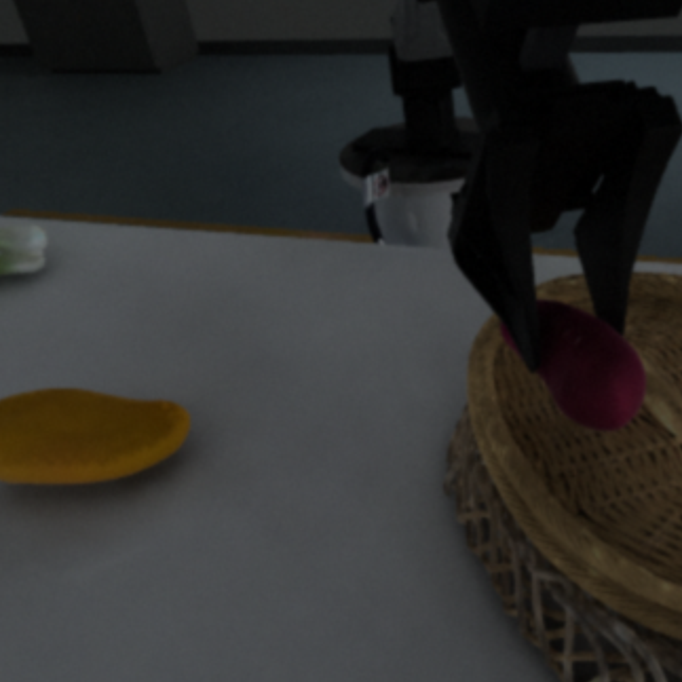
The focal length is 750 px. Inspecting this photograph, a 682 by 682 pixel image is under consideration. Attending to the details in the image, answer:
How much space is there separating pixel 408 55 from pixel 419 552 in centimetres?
59.6

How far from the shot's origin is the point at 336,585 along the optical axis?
403mm

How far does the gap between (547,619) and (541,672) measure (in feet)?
0.094

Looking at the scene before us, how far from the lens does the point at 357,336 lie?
0.605 m

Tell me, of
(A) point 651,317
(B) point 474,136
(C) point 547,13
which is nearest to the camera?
(C) point 547,13

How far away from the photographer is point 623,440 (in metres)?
0.366

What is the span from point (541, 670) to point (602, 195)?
0.758 ft

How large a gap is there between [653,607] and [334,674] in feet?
0.509

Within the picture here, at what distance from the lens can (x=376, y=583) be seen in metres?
0.399

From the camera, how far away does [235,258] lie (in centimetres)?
76.2

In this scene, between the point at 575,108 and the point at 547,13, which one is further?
the point at 575,108

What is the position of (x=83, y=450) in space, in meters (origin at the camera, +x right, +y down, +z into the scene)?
(-0.149, 0.066, 0.484)

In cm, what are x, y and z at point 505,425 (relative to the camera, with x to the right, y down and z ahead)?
(8.7, 4.4, 38.6)

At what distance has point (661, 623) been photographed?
0.285 meters

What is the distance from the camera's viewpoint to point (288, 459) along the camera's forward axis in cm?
49.7

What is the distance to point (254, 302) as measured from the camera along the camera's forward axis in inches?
26.78

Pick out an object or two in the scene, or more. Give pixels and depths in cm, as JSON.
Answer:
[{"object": "yellow fruit", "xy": [32, 452], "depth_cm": 48.6}, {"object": "purple sweet potato", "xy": [577, 376], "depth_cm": 33.2}]

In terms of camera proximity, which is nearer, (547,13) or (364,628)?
(547,13)
